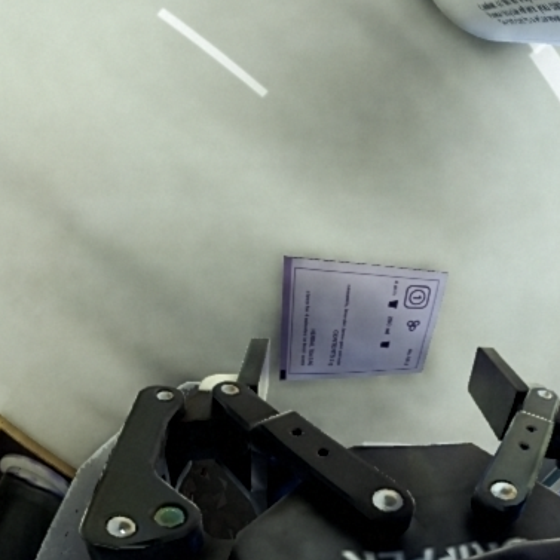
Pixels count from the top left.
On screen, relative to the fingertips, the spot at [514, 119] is higher.
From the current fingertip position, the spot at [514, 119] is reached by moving 6.1 centimetres right, 10.4 centimetres up and 0.6 centimetres forward.
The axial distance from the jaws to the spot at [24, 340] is 3.2 centimetres.
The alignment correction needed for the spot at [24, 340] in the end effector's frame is 20.2 centimetres left and 1.8 centimetres down.
